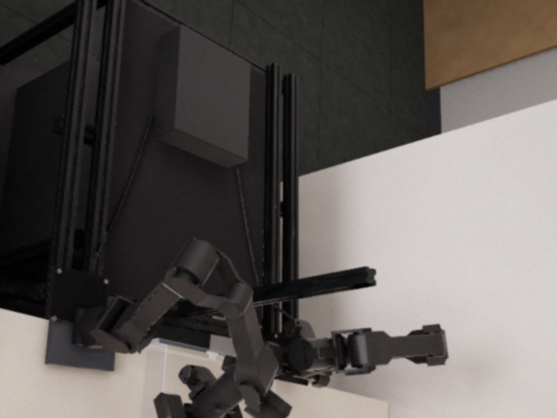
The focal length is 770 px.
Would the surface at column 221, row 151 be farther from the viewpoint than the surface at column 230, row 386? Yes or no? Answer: yes
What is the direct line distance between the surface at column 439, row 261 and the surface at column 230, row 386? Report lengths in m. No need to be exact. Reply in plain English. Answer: As the crow flies, the surface at column 439, row 261 to the surface at column 230, row 386 is 1.0 m.
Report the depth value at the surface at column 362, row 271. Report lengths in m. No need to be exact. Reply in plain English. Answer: The camera is separated from the surface at column 362, row 271 by 1.3 m.
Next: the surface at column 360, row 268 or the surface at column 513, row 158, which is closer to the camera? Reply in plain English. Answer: From the camera's viewpoint, the closer of the surface at column 360, row 268 and the surface at column 513, row 158 is the surface at column 360, row 268.
